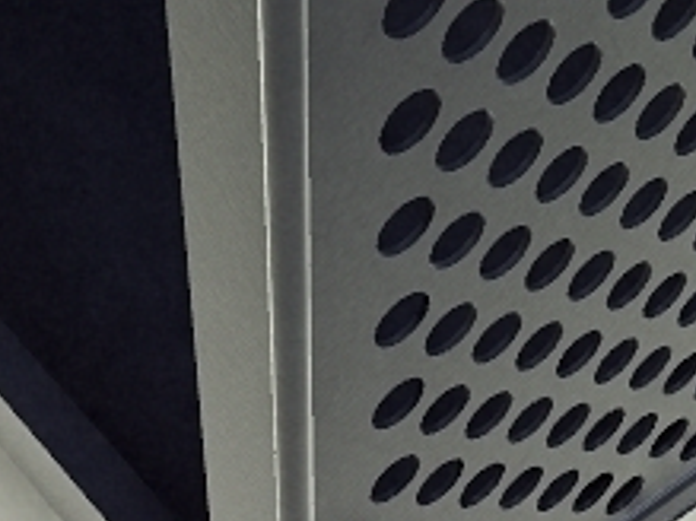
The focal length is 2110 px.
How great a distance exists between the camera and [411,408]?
177mm

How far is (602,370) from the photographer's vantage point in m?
0.252

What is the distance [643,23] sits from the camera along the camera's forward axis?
6.33 inches

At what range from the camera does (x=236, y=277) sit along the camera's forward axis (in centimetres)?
15.8

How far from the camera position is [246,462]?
178mm

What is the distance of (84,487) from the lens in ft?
0.748

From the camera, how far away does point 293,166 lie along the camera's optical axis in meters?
0.140

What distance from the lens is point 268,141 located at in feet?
0.454

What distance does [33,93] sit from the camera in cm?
27.9

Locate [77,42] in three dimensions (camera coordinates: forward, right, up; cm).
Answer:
(28.5, -3.6, 2.9)
